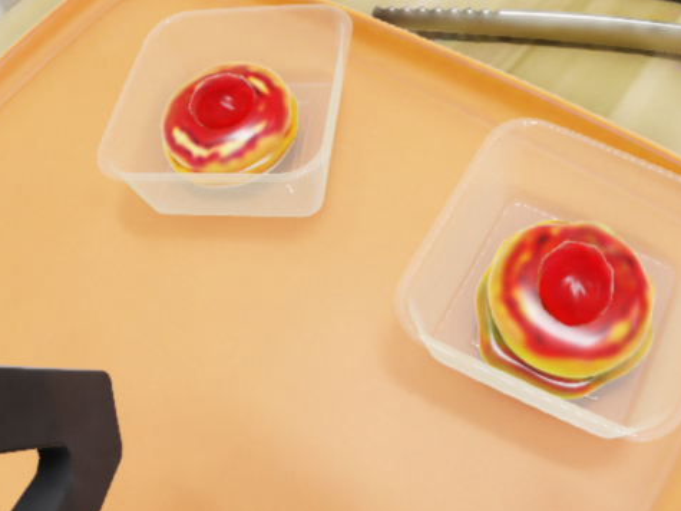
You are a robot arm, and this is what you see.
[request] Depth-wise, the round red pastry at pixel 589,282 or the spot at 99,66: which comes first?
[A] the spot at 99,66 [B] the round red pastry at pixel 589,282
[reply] B
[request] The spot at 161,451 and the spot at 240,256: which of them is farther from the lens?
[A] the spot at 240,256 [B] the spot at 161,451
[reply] A
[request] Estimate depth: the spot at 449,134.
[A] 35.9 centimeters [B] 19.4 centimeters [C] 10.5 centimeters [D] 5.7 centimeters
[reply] B
